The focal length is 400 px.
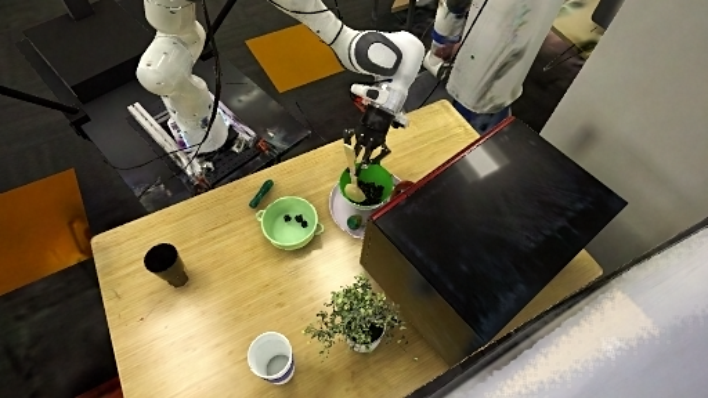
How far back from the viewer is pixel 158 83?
1012 millimetres

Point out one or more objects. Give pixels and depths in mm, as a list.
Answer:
- beige spoon (350,188): 1122 mm
- green pot (292,238): 1142 mm
- white cup (266,355): 929 mm
- green plant (374,328): 935 mm

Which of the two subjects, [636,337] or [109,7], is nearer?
[636,337]

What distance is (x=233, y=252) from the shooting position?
111.7 centimetres

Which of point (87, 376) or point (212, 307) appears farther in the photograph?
point (87, 376)

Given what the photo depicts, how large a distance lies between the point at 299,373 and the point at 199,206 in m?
0.563

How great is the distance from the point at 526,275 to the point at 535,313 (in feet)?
1.028

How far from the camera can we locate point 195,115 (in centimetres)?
121.0

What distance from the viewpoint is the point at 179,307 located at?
1.030m

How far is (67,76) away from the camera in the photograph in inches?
56.94

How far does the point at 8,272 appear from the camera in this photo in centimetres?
192.0

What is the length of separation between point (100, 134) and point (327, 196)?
0.867 metres

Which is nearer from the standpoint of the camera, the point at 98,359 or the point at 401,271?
the point at 401,271

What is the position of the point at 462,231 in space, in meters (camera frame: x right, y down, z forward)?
(0.226, 0.068, 0.842)

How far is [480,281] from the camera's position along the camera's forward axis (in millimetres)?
788

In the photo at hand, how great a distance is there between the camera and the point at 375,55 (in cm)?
90.1

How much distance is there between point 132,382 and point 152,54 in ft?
2.573

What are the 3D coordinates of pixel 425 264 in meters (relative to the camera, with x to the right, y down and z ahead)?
(0.141, 0.130, 0.800)
